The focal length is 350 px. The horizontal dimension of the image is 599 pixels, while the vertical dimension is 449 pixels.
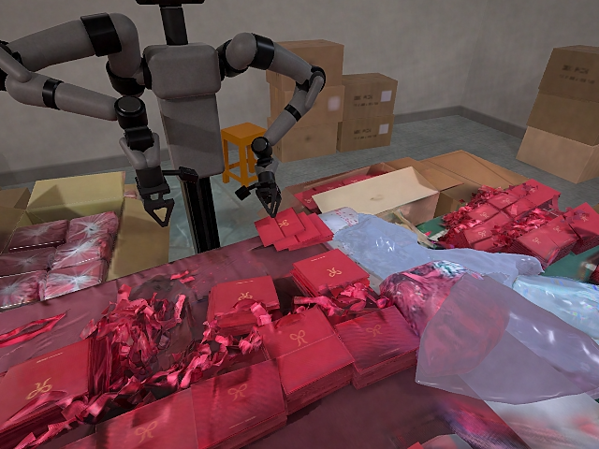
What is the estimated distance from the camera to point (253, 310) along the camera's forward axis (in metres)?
0.746

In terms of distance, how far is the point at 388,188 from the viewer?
1.503 m

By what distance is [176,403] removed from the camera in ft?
1.857

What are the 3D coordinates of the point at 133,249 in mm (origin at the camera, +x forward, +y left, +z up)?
(1247, 599, -89)

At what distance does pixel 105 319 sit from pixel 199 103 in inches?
26.16

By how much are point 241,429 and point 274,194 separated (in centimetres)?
68.2

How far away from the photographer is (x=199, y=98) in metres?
1.055

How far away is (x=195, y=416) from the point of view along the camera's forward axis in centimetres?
56.0

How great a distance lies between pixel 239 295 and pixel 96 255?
61.2 cm

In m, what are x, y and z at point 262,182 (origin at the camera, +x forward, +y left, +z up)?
(1.095, 0.117, 0.132)

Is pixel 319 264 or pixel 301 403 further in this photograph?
pixel 319 264

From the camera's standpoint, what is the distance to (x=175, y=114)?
1044mm

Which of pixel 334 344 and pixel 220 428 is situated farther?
pixel 334 344

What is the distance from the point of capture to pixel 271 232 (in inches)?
43.24

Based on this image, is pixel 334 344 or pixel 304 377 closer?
pixel 304 377

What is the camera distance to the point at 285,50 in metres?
1.040

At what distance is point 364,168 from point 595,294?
1032 mm
